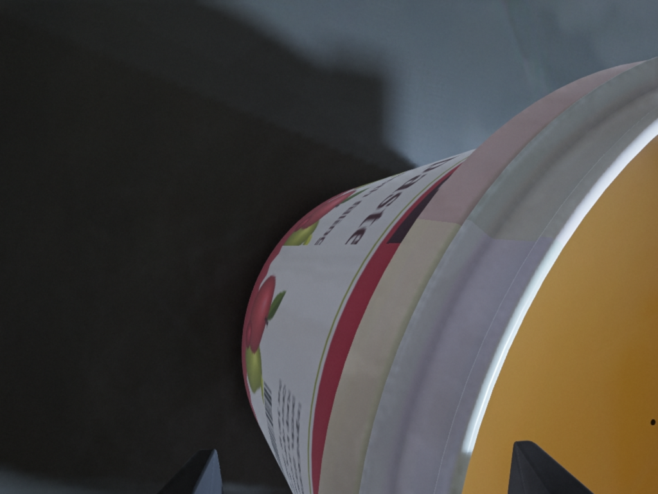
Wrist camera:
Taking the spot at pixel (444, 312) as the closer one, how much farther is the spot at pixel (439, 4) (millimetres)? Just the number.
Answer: 189
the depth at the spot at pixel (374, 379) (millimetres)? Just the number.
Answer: 108
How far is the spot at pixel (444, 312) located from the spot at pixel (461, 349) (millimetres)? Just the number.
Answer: 9
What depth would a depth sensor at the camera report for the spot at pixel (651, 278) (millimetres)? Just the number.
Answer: 176
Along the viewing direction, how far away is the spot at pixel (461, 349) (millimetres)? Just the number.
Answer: 97
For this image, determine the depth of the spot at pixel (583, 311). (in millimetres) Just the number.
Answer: 168
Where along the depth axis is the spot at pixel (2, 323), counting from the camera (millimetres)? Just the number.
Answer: 233
